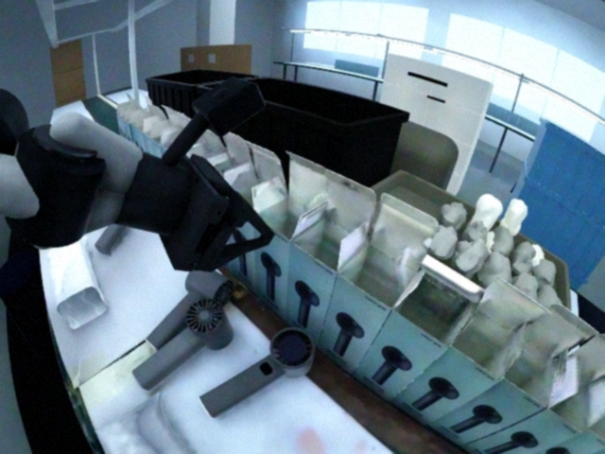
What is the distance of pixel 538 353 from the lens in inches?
8.04

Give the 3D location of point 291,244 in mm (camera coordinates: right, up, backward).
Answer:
(-13, -20, -318)

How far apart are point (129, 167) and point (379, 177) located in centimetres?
68.0

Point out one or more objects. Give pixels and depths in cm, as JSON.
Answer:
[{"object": "blue carton", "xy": [517, 385], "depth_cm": 23.3}, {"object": "grey handheld electric fan", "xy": [266, 369], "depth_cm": 30.3}, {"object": "white bag", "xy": [73, 270], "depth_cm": 34.6}]

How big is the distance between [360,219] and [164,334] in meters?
0.308

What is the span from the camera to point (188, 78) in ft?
4.115

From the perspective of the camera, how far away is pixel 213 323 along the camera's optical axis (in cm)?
33.9

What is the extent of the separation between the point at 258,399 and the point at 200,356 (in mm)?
106

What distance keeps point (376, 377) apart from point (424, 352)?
0.111 m

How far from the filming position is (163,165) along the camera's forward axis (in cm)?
17.2

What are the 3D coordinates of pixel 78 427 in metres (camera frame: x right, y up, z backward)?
(-0.932, -0.833, -0.635)

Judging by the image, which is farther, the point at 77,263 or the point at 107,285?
the point at 107,285

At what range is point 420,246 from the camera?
0.270m

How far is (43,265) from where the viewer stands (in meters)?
0.414

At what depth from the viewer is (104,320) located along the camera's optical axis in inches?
14.10

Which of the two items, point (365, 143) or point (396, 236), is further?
point (365, 143)

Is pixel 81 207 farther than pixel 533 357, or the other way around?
pixel 533 357

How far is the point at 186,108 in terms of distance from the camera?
89.3 centimetres
